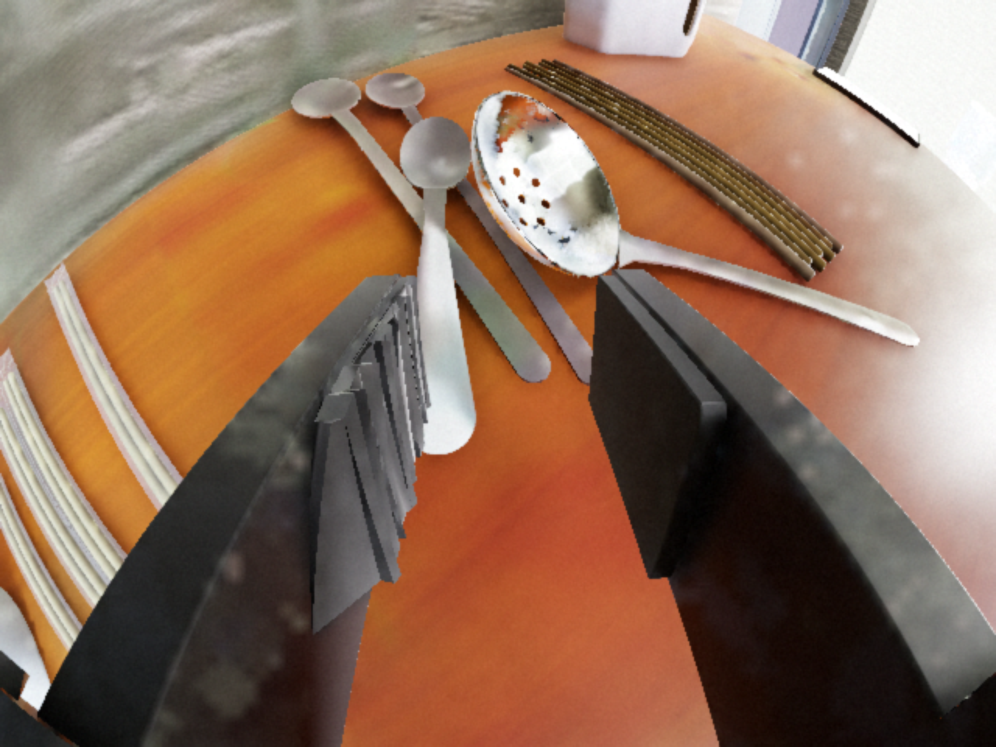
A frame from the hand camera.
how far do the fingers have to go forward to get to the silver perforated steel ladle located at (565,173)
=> 10.3 centimeters
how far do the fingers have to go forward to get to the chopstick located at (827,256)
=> 9.1 centimeters
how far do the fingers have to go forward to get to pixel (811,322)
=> 6.1 centimeters
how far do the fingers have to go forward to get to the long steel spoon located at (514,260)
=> 7.4 centimeters
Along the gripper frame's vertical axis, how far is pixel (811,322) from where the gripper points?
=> 1.6 centimeters down
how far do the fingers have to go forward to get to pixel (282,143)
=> 15.7 centimeters
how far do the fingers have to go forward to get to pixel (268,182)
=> 12.5 centimeters
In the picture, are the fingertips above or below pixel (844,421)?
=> above
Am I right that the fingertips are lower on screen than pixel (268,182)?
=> yes
